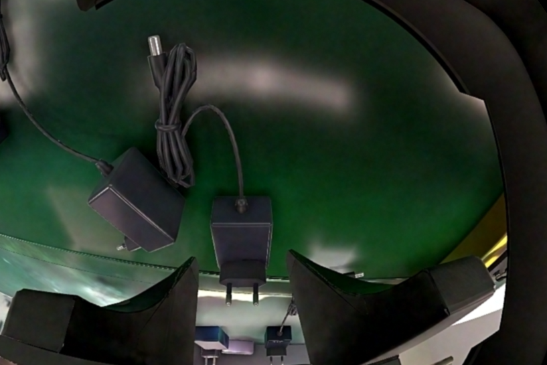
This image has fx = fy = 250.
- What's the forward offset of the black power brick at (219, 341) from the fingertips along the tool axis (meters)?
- 0.017 m
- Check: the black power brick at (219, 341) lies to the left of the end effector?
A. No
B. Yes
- B.
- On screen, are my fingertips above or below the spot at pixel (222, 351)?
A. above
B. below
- A.
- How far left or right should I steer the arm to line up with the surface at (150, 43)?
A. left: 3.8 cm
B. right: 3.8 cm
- A.
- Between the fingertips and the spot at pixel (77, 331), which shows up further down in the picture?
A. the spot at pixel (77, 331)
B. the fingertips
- A.
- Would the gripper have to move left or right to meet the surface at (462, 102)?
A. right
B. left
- A.
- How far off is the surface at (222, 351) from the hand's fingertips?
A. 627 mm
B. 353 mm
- B.
